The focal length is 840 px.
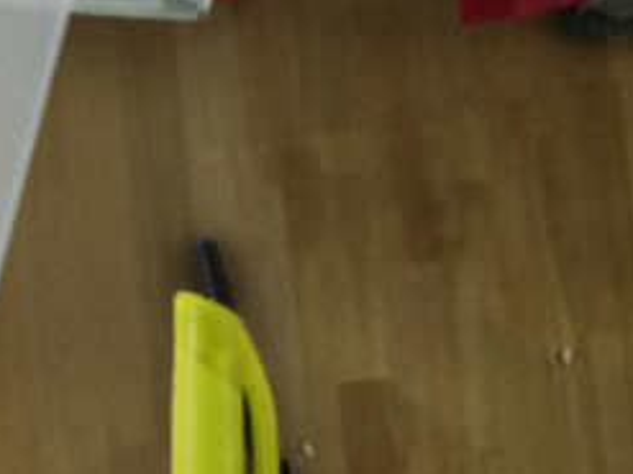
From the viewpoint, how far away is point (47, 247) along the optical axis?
1.109 feet

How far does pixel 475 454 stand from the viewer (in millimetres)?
348

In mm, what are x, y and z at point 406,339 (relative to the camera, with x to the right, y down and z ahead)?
(36, 44, 352)

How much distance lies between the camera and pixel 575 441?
0.35 metres

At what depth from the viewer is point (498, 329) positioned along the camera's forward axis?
0.36m

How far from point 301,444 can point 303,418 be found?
0.01 m

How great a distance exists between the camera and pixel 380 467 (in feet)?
1.12

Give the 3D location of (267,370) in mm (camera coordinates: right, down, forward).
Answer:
(-21, 56, 342)

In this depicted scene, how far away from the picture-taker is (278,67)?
0.36 m

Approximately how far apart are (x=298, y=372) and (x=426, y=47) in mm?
146

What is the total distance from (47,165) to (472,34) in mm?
186

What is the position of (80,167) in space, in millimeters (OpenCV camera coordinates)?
(-98, -28, 345)

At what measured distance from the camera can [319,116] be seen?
1.184 ft

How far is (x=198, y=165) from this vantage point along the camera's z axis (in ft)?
1.15

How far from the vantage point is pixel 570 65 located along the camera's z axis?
378 mm
